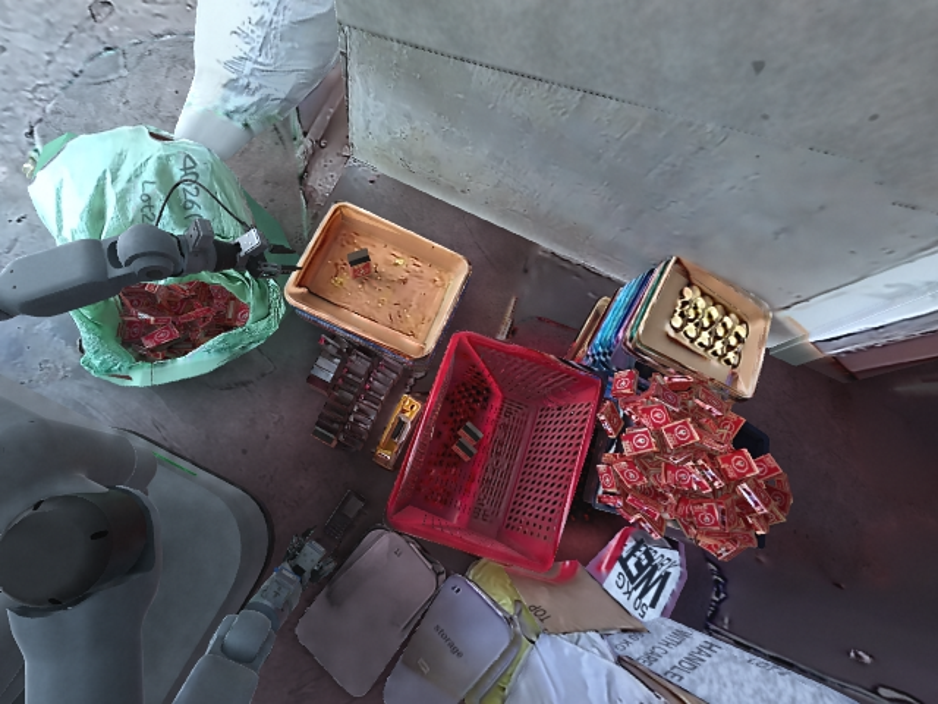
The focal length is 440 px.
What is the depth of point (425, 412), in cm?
111.8
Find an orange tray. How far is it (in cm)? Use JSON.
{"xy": [394, 308], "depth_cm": 123.9}
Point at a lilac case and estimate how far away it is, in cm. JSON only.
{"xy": [478, 640], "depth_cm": 107.1}
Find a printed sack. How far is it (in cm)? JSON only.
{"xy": [698, 668], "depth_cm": 110.4}
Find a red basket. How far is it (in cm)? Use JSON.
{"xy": [456, 370], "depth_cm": 132.3}
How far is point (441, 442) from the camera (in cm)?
128.4
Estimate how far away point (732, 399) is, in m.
1.27
